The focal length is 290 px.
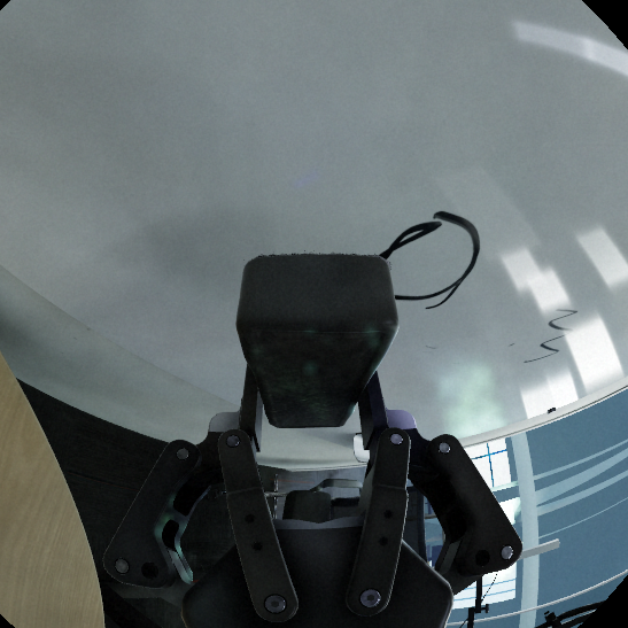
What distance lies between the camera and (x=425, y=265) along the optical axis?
17.8 centimetres

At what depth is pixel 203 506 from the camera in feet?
3.568

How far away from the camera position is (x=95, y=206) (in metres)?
0.126

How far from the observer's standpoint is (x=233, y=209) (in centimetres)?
14.1

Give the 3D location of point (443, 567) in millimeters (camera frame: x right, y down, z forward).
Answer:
(47, 88, 68)

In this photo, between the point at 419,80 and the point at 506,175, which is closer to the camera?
the point at 419,80

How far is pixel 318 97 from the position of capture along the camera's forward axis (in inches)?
3.75

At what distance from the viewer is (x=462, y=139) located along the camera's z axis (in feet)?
0.352

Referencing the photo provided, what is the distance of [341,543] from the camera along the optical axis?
69 mm

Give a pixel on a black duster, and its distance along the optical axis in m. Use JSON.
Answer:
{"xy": [330, 305], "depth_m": 0.082}

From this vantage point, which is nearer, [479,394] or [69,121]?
[69,121]

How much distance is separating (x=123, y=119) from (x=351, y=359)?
14.3 cm

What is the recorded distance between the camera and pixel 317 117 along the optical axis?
0.338 ft

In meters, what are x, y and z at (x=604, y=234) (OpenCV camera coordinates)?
(0.229, -0.060, 0.141)

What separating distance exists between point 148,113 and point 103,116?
0.080ft

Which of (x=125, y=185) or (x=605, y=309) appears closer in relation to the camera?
(x=125, y=185)

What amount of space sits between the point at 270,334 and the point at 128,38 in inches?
5.23

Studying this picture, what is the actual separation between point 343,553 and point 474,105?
17.7cm
